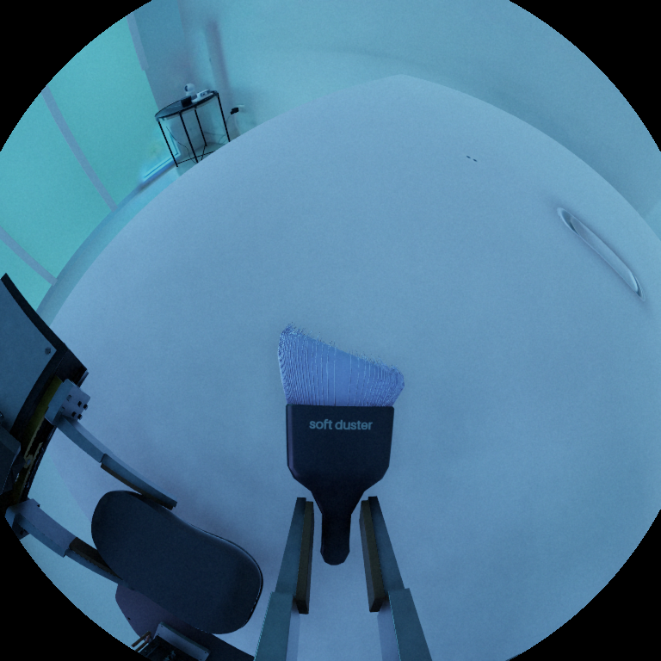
Let me know the depth of the black computer mouse at (222, 577).
1: 0.6 inches
2: 1.1 inches
3: 1.7 inches
4: 2.9 inches
4
What's the camera's distance to the point at (231, 546)?
1: 3.5 inches
2: 0.4 inches
3: 0.8 inches
4: 1.7 inches
1
Tell me the distance from the viewpoint to the small black brush at (363, 398).
1: 1.6 inches
2: 2.5 inches
3: 3.9 inches
3
Judge whether the point at (312, 409) lies more than 2 inches away from the camera.
1: No
2: Yes
2
The point at (201, 567) — depth?
1: 2.9 inches
2: 1.7 inches
1
What's the depth of the side table at (182, 110) in this frame?
1: 71.5 inches
2: 21.9 inches
3: 39.6 inches
3
Distance between the side table at (182, 110) and the point at (134, 509) please
1: 22.5 inches
2: 75.2 inches
3: 12.3 inches
4: 41.1 inches
2
